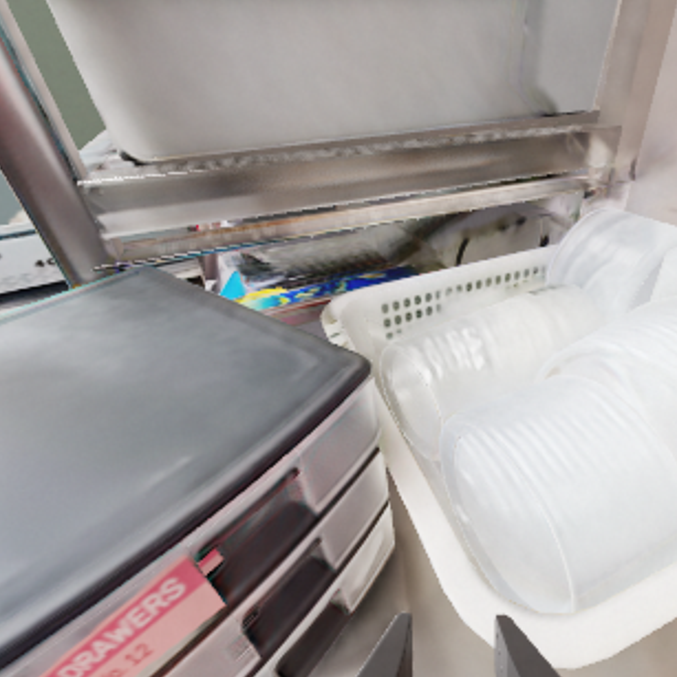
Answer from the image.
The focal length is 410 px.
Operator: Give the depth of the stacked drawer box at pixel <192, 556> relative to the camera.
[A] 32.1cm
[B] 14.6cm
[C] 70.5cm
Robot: B
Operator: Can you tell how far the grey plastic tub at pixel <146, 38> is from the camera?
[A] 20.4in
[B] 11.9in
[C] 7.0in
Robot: B
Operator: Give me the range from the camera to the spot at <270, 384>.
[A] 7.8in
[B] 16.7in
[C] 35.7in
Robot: A
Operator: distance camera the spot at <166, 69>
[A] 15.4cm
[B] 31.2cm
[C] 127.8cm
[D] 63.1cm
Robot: B
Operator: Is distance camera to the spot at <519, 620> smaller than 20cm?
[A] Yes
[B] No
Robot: A
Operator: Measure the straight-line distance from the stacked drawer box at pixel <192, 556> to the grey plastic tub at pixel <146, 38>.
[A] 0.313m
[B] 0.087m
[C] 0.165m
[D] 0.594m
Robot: A
